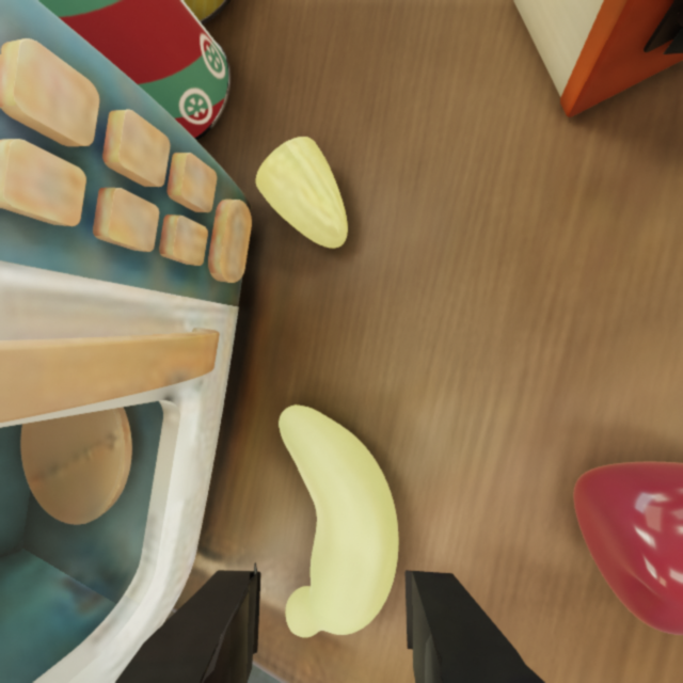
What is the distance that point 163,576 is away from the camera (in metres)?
0.14

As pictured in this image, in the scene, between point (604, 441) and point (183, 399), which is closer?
point (604, 441)

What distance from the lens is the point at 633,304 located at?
11.5 cm

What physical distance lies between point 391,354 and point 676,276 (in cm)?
10.1

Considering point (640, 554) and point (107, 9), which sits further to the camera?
point (107, 9)

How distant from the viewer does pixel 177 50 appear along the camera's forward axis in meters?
0.14

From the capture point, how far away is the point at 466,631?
0.209ft

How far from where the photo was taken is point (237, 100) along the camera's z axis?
168mm

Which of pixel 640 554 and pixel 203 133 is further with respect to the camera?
pixel 203 133

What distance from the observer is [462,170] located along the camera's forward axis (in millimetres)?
133

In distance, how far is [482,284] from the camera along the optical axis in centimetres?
13.0

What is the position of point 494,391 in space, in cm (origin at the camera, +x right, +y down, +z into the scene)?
(6.0, 2.0, 12.9)

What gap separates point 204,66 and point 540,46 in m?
0.14

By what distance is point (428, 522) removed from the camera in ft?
0.45

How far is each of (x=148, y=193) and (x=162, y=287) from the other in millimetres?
31

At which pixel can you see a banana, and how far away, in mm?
(351, 517), 118 mm

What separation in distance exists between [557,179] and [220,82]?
6.34 inches

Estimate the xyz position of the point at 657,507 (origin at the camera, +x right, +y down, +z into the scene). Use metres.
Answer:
(0.082, 0.043, 0.085)
